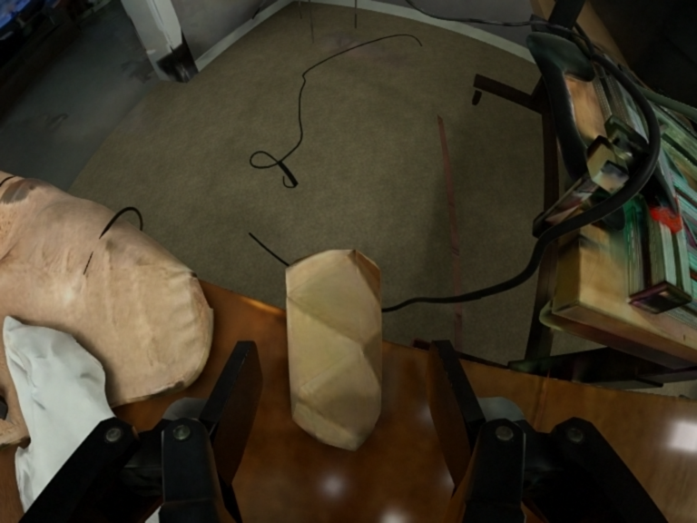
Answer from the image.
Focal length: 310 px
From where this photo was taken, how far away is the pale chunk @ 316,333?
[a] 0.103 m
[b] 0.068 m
a
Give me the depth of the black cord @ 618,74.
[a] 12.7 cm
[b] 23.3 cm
a
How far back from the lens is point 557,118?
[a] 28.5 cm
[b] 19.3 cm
b
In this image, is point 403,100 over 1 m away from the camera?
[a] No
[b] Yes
b
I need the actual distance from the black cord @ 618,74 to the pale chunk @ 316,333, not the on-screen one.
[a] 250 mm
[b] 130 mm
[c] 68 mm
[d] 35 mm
a
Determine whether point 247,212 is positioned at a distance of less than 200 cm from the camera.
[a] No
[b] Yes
b
